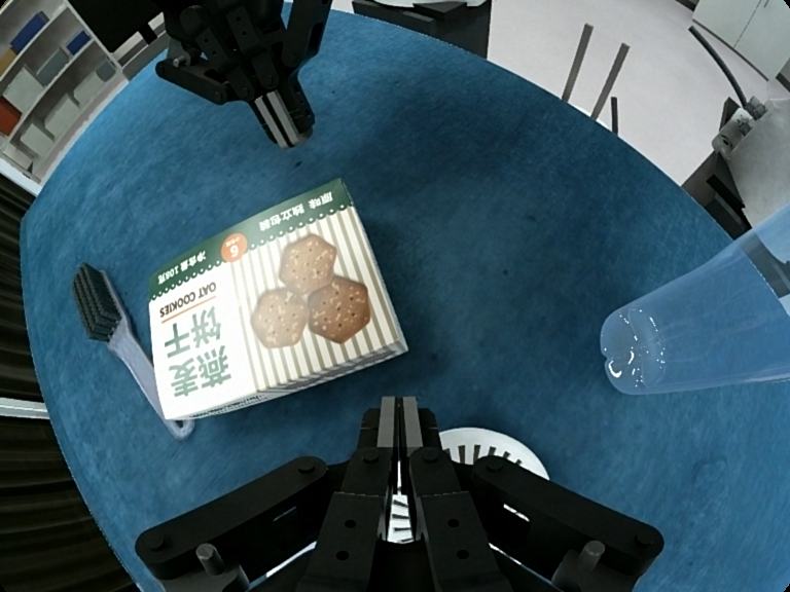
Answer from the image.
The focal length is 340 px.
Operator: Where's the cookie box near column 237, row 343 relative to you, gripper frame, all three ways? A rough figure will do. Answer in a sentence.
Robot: 9 cm to the left, 2 cm up and 4 cm forward to get there.
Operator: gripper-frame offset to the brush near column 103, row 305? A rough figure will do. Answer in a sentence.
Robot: In the end effector's own frame, reaching the brush near column 103, row 305 takes a move of 24 cm to the left, 3 cm up and 8 cm forward.
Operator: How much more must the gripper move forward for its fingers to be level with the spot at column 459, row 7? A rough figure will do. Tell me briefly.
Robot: Close to 24 cm.
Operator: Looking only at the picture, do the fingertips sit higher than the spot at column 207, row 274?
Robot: No.
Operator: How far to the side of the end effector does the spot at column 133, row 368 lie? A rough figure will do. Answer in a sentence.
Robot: It comes to 22 cm to the left.
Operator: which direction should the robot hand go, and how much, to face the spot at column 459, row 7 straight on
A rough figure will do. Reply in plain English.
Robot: 7 cm to the right and 35 cm up to line up with the spot at column 459, row 7.
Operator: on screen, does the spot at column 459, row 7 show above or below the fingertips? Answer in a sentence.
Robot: The spot at column 459, row 7 appears above the fingertips in the photo.
